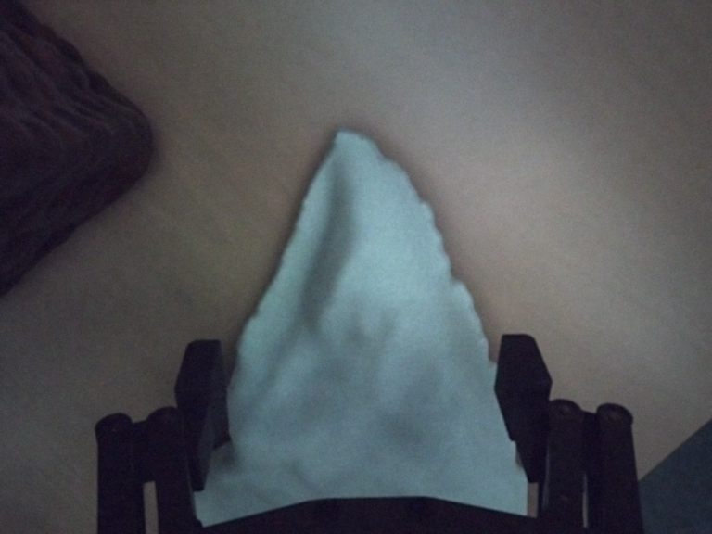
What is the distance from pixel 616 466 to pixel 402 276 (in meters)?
0.074

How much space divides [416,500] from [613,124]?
13.5 centimetres

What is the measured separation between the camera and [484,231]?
0.664ft

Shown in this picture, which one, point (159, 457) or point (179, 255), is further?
point (179, 255)

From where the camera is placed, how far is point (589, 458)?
14.2 cm

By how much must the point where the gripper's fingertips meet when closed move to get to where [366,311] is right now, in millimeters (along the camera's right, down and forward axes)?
(1, -14, 17)

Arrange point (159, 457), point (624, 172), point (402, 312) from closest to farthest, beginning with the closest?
1. point (159, 457)
2. point (402, 312)
3. point (624, 172)

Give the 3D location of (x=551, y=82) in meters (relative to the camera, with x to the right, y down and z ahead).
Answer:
(0.058, -0.055, 0.195)

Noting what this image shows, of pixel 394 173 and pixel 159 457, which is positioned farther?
pixel 394 173

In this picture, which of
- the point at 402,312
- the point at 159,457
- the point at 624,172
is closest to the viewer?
the point at 159,457

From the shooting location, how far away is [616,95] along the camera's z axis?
0.196 m

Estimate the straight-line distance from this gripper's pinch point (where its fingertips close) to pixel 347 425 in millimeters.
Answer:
26

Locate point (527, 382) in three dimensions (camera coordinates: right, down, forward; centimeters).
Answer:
(3.8, 2.6, 14.7)

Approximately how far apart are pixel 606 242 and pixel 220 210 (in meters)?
0.120

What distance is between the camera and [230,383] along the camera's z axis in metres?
0.204

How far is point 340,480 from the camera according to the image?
0.611ft

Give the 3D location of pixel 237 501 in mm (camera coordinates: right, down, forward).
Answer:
(-36, 72, 201)

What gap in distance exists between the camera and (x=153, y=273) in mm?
202

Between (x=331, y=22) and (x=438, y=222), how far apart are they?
67 millimetres

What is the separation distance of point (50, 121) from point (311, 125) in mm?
78

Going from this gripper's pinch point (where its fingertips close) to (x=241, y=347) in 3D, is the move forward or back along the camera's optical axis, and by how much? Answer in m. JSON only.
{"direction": "forward", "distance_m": 0.036}

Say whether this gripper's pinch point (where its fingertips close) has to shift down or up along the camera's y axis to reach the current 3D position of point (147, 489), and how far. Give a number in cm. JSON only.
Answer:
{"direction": "down", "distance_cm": 4.7}

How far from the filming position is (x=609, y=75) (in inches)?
7.67

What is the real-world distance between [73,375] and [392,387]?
0.103m

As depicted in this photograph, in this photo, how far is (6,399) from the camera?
0.682 feet

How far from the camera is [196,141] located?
0.640ft

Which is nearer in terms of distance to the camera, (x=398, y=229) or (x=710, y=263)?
(x=398, y=229)
